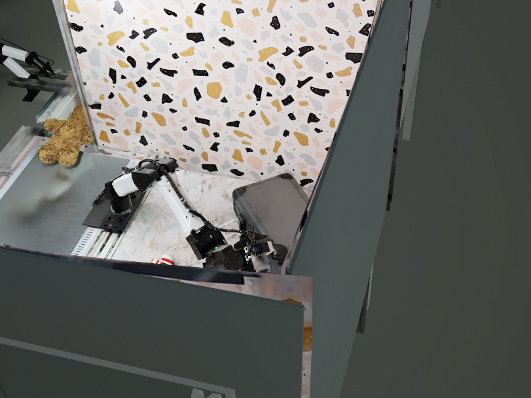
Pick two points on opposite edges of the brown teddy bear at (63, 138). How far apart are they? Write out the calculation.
True size ≈ 18.0 cm
Opposite edges: (41, 146), (90, 130)
Size in the image = √((90 − 41)² + (146 − 130)²) = 52 px
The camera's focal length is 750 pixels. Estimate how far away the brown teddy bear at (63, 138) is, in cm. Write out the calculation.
Distance from the camera = focal length × true size ÷ size in the image = 750 × 18.0 ÷ 52 = 259.6 cm
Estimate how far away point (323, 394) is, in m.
1.625
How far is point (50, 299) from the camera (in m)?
1.081
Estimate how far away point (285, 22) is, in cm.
218.7
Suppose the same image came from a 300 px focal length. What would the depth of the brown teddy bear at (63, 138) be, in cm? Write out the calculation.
Distance from the camera = focal length × true size ÷ size in the image = 300 × 18.0 ÷ 52 = 103.8 cm
